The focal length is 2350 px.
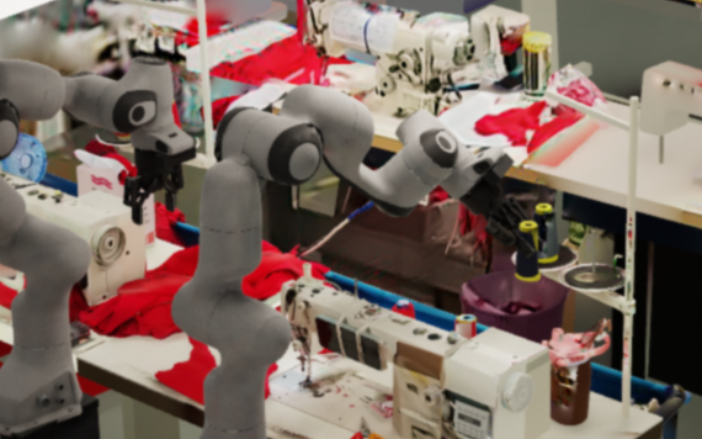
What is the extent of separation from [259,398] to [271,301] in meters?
0.43

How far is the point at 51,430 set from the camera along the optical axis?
457.1cm

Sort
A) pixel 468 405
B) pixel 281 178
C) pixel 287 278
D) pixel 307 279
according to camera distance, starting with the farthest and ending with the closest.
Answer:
pixel 287 278 > pixel 307 279 > pixel 468 405 > pixel 281 178

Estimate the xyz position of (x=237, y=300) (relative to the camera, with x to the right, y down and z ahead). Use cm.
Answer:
(-20.1, 14.3, 414.7)

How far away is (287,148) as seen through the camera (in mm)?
4028

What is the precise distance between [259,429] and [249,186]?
0.47 metres

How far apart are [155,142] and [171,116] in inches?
2.62

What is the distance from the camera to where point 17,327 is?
4534 mm

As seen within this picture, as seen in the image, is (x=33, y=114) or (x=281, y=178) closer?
(x=281, y=178)

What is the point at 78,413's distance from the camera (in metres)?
4.58

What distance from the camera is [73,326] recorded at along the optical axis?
4907 mm

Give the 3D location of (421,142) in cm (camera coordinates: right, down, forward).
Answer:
(13.1, -14.3, 435.2)

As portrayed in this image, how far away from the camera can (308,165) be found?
4.05m

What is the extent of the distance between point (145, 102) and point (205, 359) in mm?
568

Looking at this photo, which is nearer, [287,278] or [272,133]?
[272,133]

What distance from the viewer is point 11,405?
14.813 ft

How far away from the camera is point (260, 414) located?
423.7 centimetres
